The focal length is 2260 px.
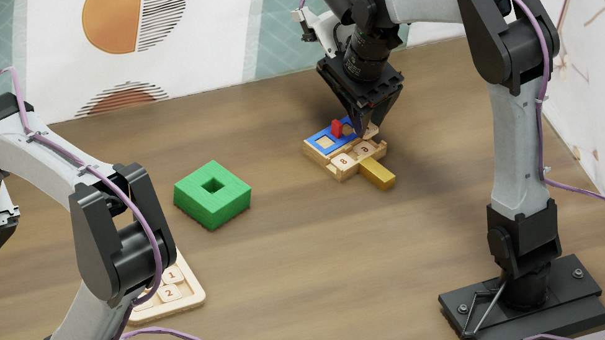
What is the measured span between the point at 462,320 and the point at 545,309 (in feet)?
0.382

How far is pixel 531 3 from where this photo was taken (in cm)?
277.6

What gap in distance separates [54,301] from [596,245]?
0.745 meters

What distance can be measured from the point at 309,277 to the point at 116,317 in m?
0.508

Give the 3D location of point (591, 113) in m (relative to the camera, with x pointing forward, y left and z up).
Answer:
(3.163, -0.404, 0.079)

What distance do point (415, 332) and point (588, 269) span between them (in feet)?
0.903

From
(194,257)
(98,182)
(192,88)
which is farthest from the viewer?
(192,88)

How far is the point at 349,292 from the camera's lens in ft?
9.799

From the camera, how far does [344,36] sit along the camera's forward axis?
10.235ft

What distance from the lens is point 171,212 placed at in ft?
10.070

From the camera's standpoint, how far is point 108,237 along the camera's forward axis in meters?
2.425

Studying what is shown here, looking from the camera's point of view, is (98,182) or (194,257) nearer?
(98,182)

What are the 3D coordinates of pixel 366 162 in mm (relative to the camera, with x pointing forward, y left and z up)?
(3146, -89, 10)

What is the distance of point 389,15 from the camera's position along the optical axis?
293.1 centimetres

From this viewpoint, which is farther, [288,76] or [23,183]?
[288,76]

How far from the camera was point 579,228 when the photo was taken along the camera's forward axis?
3113mm

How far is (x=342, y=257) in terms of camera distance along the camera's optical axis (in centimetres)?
303.4
